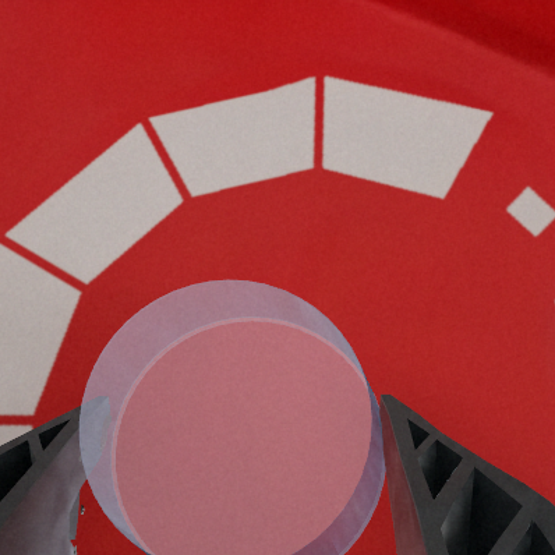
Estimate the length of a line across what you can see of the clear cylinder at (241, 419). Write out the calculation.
Actual size ~ 3.7 cm
Edge pixels: (79, 419), (380, 419)
Size in pixels = 380 - 79 = 301 px
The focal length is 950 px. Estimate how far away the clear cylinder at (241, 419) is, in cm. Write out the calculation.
Distance = focal length * actual size / size in pixels = 950 * 3.7 / 301 = 11.7 cm
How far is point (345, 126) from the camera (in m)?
0.19
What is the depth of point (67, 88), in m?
0.19
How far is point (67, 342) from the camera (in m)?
0.18
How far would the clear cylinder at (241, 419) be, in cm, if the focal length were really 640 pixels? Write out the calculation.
Distance = focal length * actual size / size in pixels = 640 * 3.7 / 301 = 7.9 cm
